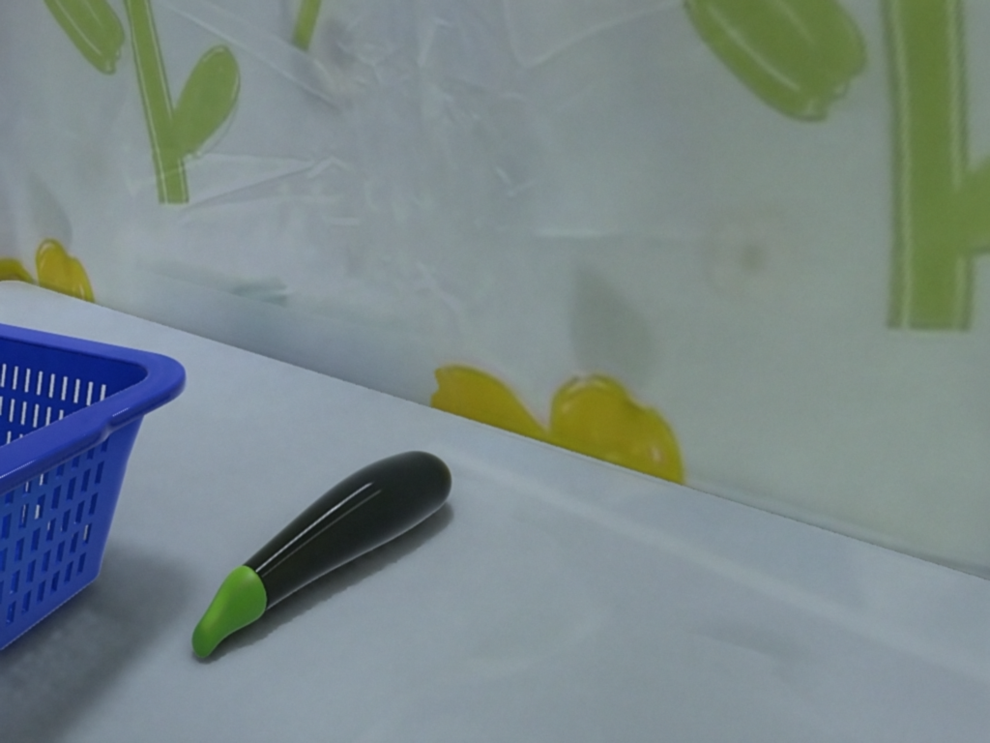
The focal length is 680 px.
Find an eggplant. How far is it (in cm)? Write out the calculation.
Location: (369, 524)
Edge pixels: (206, 609), (443, 462)
Apparent span = √((443 - 206)² + (609 - 462)²) = 279 px
Actual span ≈ 14.9 cm
Distance = focal length · actual span / apparent span = 680 · 14.9 / 279 = 36.3 cm
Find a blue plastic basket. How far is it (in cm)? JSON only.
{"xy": [73, 483], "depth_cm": 28.8}
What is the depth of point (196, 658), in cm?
30.2
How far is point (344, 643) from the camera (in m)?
0.317
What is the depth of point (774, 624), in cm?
35.1
